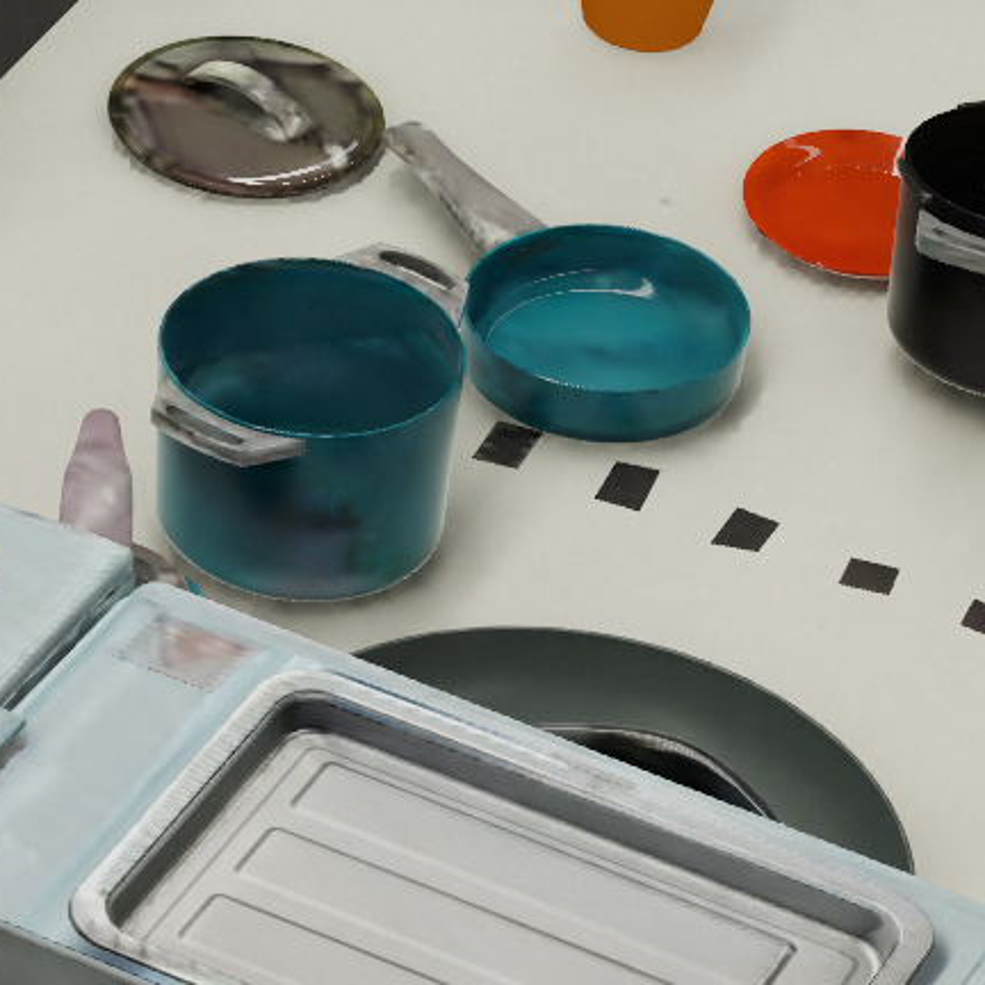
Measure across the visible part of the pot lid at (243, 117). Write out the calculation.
Real span ≈ 11.3 cm
Edges: (107, 117), (384, 117)
Span in the image = 384 − 107 = 277 px
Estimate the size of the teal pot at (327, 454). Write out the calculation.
Real span ≈ 11.3 cm
Edges: (153, 404), (455, 432)
Span in the image = √((455 − 153)² + (432 − 404)²) = 303 px
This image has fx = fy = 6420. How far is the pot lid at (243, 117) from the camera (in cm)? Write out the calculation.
Distance = focal length × real span / span in the image = 6420 × 11.3 / 277 = 261.9 cm
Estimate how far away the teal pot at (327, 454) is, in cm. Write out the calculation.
Distance = focal length × real span / span in the image = 6420 × 11.3 / 303 = 239.4 cm
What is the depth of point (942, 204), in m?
2.447
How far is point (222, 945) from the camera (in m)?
1.908
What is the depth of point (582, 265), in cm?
253.2
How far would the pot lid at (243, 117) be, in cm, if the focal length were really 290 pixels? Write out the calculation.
Distance = focal length × real span / span in the image = 290 × 11.3 / 277 = 11.8 cm
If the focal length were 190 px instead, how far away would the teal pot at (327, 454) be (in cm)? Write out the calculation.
Distance = focal length × real span / span in the image = 190 × 11.3 / 303 = 7.1 cm
